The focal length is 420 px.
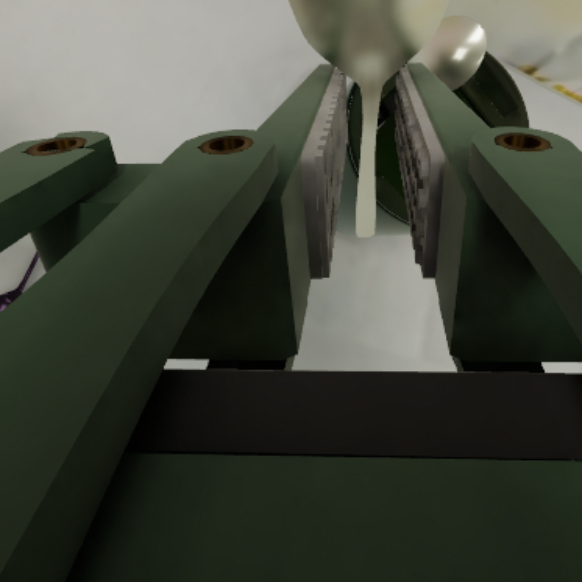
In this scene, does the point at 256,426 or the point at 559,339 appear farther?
the point at 559,339

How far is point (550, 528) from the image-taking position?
2.0 centimetres

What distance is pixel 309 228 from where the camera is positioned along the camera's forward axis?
2.50 inches

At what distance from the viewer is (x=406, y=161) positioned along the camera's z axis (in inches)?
3.16

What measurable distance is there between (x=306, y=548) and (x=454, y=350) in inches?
1.60

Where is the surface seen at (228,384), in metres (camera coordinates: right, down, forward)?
(-0.003, 0.005, 0.028)

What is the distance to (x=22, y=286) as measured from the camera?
0.454 metres

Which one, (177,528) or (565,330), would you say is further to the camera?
(565,330)

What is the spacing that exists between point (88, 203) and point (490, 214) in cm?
4.4

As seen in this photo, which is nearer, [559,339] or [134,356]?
[134,356]

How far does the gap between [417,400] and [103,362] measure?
0.017 metres

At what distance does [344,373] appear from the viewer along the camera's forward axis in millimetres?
27

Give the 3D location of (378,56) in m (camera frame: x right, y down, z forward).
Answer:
(0.021, -0.055, 0.085)

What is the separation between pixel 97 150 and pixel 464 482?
5.0cm

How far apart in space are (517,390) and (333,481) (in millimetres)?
11

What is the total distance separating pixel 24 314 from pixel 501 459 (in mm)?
27

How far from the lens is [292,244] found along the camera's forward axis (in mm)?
53

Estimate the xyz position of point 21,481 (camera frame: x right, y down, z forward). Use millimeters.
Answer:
(-10, 6, 20)

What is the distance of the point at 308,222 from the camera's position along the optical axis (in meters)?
0.063

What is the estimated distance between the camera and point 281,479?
0.023 meters

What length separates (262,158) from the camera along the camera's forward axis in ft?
0.140
